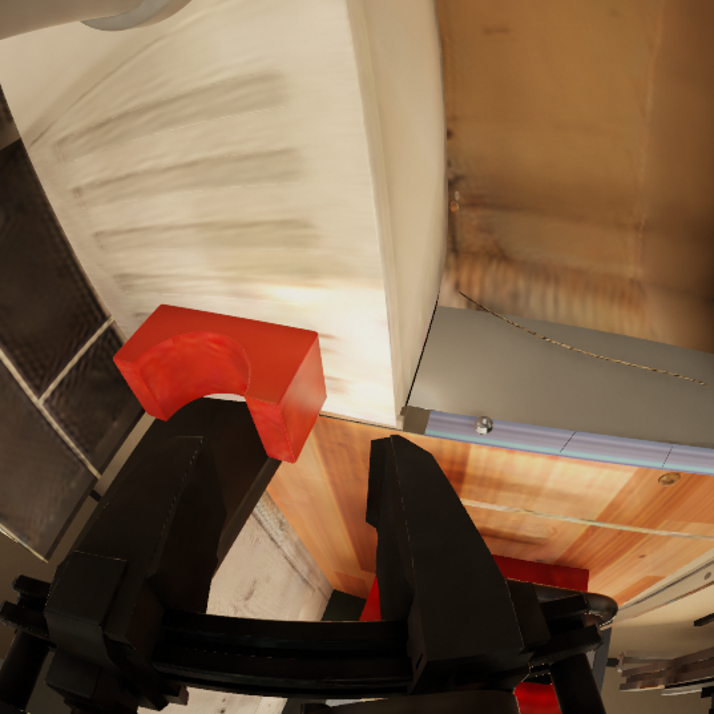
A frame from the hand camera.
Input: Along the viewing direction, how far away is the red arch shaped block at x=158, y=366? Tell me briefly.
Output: The z-distance from the camera to the red arch shaped block at x=158, y=366 is 4.8 inches.
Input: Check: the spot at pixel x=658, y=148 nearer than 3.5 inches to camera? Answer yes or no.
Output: No.
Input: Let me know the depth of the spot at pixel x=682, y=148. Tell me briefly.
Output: The spot at pixel x=682, y=148 is at a depth of 4.9 inches.
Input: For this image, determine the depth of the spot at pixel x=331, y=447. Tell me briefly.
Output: The spot at pixel x=331, y=447 has a depth from the camera of 6.5 inches.
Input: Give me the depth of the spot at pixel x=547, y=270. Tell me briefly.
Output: The range from the camera to the spot at pixel x=547, y=270 is 7.2 inches.
